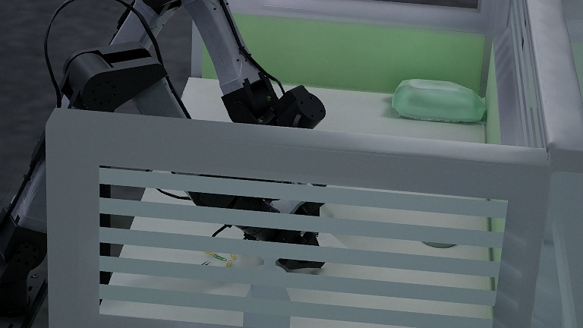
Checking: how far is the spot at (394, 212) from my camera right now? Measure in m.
2.68

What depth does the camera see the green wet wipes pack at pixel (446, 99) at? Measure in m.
3.02

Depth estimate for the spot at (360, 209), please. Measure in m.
2.68

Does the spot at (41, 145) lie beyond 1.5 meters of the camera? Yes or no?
Yes

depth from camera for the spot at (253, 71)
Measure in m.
2.60

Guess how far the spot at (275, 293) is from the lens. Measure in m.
2.09

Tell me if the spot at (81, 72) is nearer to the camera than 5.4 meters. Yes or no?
Yes

